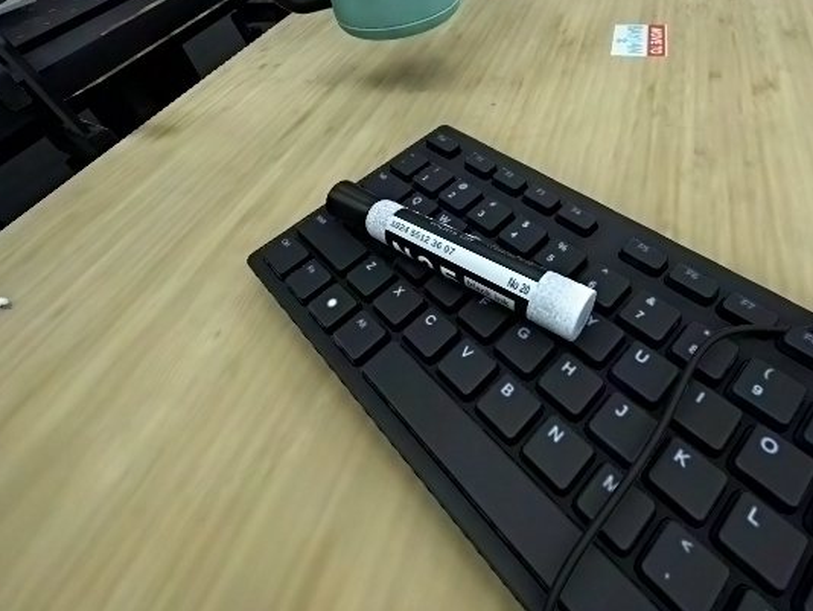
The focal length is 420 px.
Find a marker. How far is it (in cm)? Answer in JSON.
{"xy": [536, 303], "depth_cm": 13.6}
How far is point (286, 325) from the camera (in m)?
0.190
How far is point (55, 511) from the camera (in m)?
0.150
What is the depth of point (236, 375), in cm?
17.7
